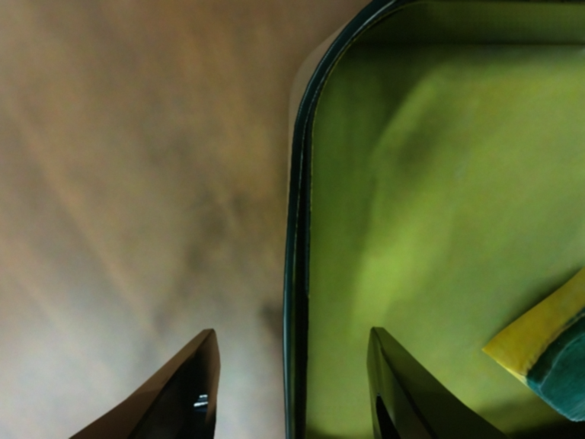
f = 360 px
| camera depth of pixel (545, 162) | 11.0 cm |
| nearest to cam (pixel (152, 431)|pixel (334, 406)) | pixel (152, 431) |
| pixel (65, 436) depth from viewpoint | 12.7 cm |
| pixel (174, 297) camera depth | 11.4 cm |
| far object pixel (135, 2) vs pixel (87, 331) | pixel (87, 331) |
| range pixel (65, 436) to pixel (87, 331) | 4.8 cm |
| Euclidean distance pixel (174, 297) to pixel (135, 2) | 8.1 cm |
